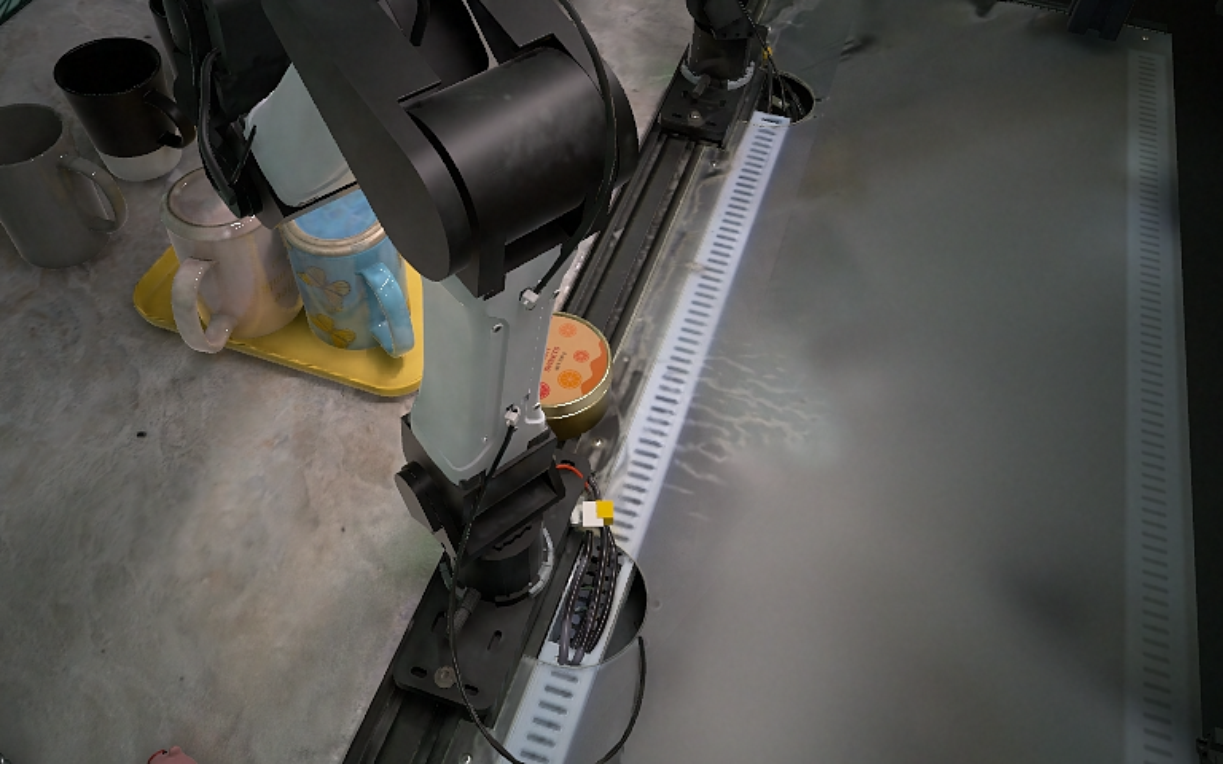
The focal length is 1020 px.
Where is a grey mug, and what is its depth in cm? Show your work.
Position in the image: (37, 225)
Edge pixels: (63, 117), (63, 268)
Size in pixels = 268 - 117 = 151 px
True size ≈ 12.9 cm
Distance from the camera = focal length × true size / size in pixels = 1020 × 12.9 / 151 = 87.1 cm
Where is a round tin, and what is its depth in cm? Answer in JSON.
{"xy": [585, 419], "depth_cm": 77.0}
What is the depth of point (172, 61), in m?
0.984
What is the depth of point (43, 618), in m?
0.675
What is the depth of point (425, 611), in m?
0.666
